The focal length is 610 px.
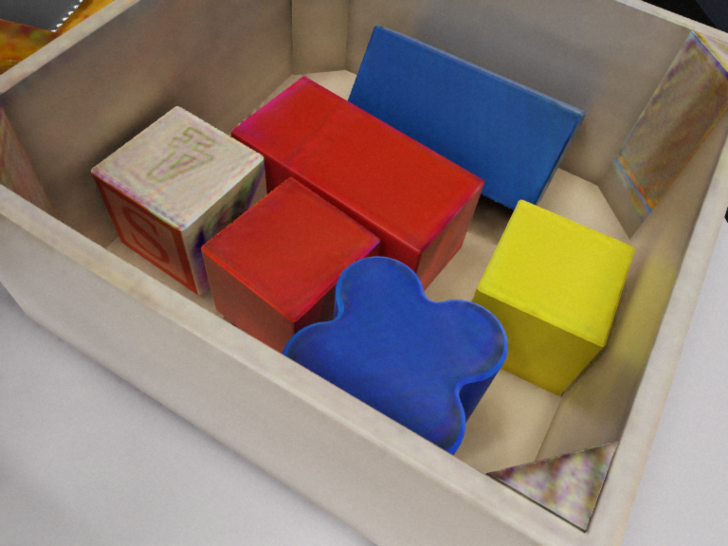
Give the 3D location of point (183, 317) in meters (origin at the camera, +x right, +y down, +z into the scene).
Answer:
(-0.027, 0.007, 0.091)

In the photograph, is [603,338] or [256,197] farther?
[256,197]

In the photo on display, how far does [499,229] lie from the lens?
0.584 ft

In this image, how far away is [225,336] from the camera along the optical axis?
9.0 cm

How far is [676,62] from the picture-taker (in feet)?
0.494

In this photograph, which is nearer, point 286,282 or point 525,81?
point 286,282

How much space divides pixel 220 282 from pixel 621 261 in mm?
92

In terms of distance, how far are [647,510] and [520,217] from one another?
2.92 inches

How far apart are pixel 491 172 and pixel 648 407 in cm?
8.4

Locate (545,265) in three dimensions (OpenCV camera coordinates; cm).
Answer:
(4.1, -0.2, 13.7)

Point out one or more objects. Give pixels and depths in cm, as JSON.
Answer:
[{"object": "yellow cube", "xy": [578, 279], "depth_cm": 13.6}]

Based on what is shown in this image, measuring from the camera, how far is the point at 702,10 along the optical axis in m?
1.599

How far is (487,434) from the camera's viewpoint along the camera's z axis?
5.64 inches

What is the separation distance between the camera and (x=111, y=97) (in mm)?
139

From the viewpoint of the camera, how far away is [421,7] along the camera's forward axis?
0.178m

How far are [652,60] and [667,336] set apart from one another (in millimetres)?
90

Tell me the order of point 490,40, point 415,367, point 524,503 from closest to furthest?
point 524,503, point 415,367, point 490,40

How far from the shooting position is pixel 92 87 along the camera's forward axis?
13.2 cm
